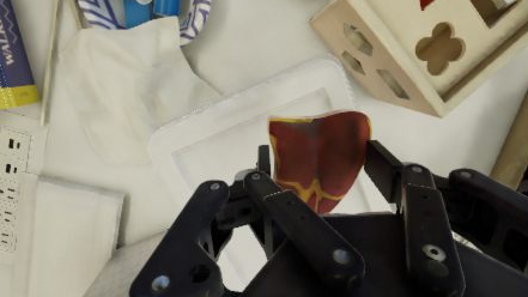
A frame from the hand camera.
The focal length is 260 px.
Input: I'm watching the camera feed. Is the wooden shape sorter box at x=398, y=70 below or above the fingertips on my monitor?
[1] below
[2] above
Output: 2
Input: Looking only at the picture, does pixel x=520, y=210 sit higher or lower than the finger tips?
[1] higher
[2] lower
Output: 2
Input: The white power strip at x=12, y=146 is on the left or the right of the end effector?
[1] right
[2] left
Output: 2
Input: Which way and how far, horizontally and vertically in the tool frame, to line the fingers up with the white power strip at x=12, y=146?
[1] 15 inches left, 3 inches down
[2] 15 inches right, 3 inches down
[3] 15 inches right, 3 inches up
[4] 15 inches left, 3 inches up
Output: 1
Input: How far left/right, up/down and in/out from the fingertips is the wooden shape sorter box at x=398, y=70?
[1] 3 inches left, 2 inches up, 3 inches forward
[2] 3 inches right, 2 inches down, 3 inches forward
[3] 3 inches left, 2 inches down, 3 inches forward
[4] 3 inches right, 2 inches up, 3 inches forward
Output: 4
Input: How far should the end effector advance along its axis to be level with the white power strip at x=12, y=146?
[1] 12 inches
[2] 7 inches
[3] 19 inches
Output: 2
